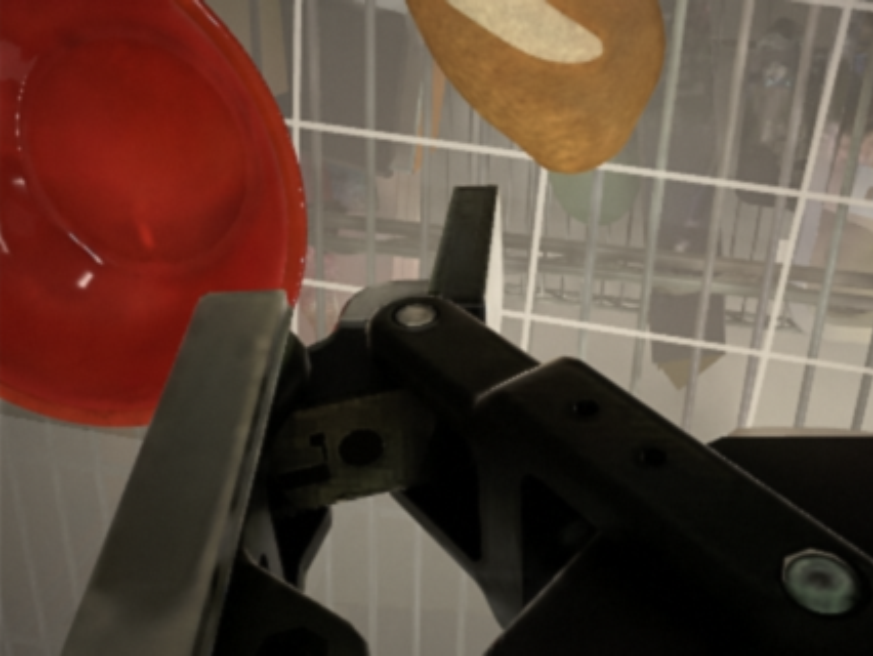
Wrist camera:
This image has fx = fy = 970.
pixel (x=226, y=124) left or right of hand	left
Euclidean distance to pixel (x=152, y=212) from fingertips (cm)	25.2
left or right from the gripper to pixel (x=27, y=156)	left
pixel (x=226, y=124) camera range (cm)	33.2
